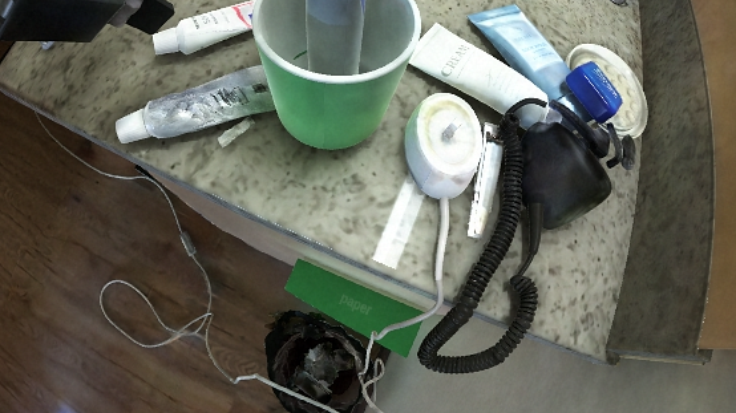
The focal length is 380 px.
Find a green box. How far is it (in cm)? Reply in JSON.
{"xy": [352, 298], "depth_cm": 64.5}
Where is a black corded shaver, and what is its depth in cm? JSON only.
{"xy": [581, 175], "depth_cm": 20.4}
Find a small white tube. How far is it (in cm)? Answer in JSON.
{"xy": [199, 36], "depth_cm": 22.0}
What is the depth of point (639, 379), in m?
0.195
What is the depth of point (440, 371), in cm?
23.2
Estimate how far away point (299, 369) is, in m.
0.861
